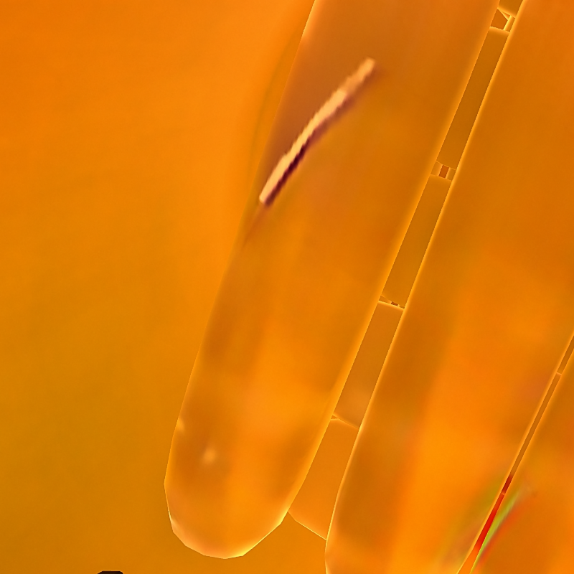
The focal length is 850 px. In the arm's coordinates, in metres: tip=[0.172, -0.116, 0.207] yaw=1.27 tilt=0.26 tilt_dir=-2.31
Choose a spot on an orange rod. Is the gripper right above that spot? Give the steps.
Orange rod: pixel (429, 429)
Spot straight below the gripper: (501, 300)
Offset right in the picture ≈ -0.021 m
Offset up in the picture ≈ -0.041 m
Picture right, in the arm's axes = (cos(yaw), sin(yaw)) = (cos(1.27), sin(1.27)) = (0.296, 0.955)
Picture up, in the arm's axes = (-sin(yaw), cos(yaw)) = (-0.955, 0.296)
Move = offset right · picture right + offset up · picture up = -0.021 · (0.296, 0.955) + (-0.041) · (-0.955, 0.296) = (0.033, -0.032) m
Target = tip + move = (0.172, -0.116) + (0.033, -0.032) = (0.205, -0.148) m
Length of the move = √(0.033² + (-0.032)²) = 0.046 m
Lined up (within 0.02 m)? 0.046 ≥ 0.02, so no
